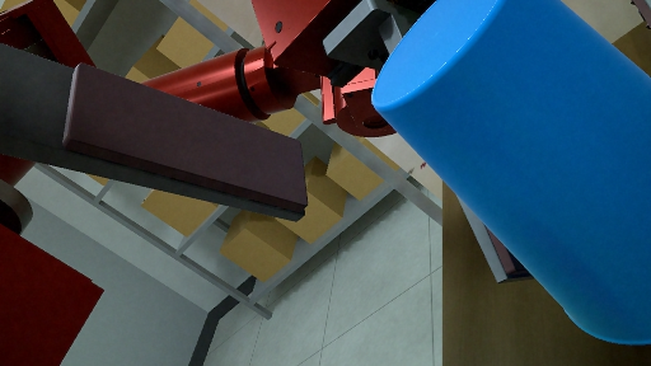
Operator: What's the depth to the surface at (626, 303)?
a) 5.2 inches b) 9.7 inches c) 18.0 inches d) 33.4 inches
Robot: a
Operator: The surface at (6, 362) and the surface at (408, 26): distance?
a) 3.6 inches b) 2.1 inches c) 6.3 inches d) 11.1 inches
Robot: d
Operator: Now determine: the surface at (408, 26) or the surface at (6, 286), which is farther from the camera?
a) the surface at (6, 286) b) the surface at (408, 26)
Robot: a
